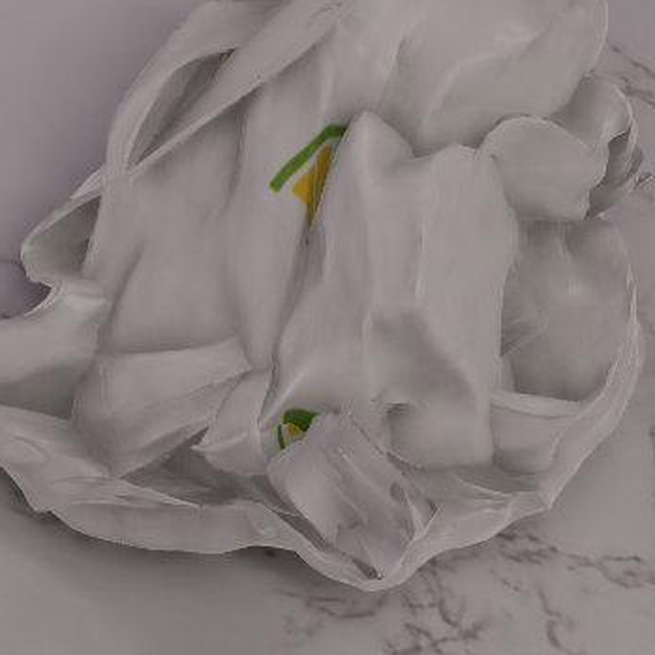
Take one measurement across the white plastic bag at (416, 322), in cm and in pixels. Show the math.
Real size ≈ 17.5 cm
Endpoints: (118, 107), (592, 449)
Apparent size = √((592 - 118)² + (449 - 107)²) = 584 px
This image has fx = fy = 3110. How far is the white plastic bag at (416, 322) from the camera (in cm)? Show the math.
Distance = focal length · real size / apparent size = 3110 · 17.5 / 584 = 93.2 cm
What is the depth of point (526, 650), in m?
0.95
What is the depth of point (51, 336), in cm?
93.9
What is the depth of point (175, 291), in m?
0.93
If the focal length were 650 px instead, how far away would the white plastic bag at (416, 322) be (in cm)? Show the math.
Distance = focal length · real size / apparent size = 650 · 17.5 / 584 = 19.5 cm
